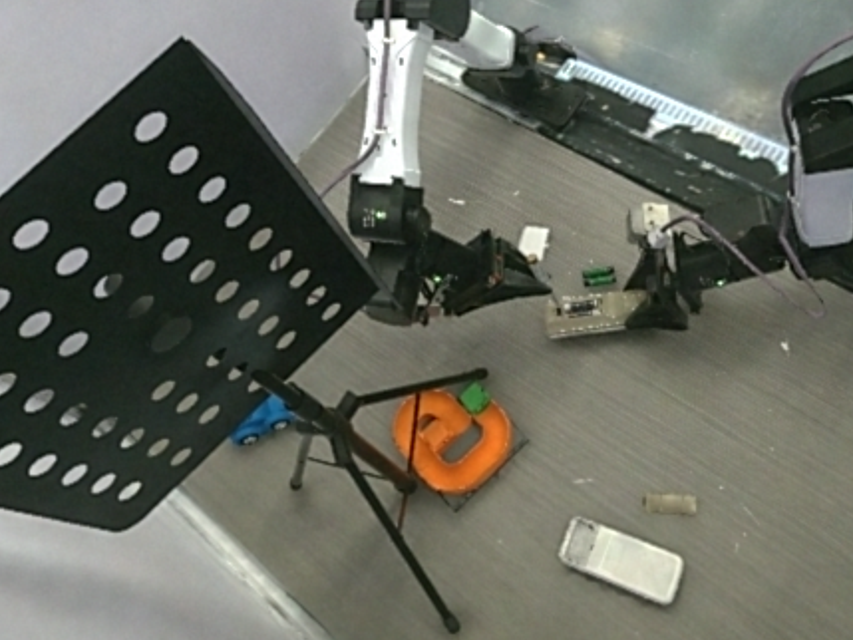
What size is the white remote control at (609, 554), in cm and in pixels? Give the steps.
Real size: about 13.3 cm
Edges: (565, 537), (677, 582)
Apparent size = sqrt((677 - 565)^2 + (582 - 537)^2) = 121 px
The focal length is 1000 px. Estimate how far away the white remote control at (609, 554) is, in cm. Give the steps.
Distance from the camera = focal length * real size / apparent size = 1000 * 13.3 / 121 = 109.9 cm
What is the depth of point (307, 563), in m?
1.26
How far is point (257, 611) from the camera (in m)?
1.24
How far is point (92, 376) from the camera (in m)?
0.75
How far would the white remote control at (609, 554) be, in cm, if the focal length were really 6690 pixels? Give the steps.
Distance from the camera = focal length * real size / apparent size = 6690 * 13.3 / 121 = 735.3 cm
